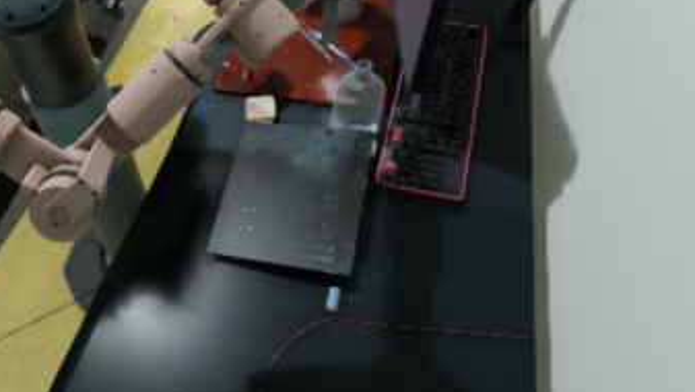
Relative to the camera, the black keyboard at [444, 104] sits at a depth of 119 cm.
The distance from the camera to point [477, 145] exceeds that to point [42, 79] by 20 cm.
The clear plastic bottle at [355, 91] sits 105 cm from the camera.
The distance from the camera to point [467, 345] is 95 cm.
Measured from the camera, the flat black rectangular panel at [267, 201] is 103 cm away.
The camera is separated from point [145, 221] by 101 cm.
